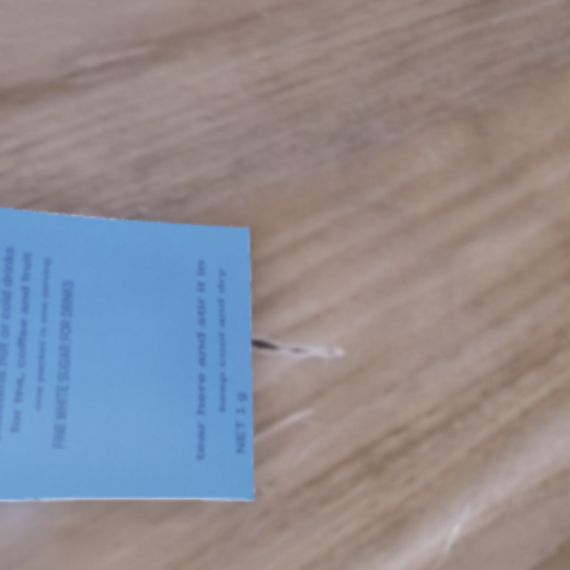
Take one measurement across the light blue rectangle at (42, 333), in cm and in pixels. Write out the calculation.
Actual size ≈ 6.3 cm
Endpoints: (42, 212), (42, 499)
Size in the image = 499 - 212 = 287 px
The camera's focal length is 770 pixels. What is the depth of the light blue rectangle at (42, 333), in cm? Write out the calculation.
Distance = focal length × actual size / size in the image = 770 × 6.3 / 287 = 16.9 cm
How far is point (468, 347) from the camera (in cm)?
19.8
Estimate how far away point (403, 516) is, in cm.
17.8
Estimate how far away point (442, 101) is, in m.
0.221
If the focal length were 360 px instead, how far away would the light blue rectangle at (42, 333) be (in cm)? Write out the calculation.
Distance = focal length × actual size / size in the image = 360 × 6.3 / 287 = 7.9 cm
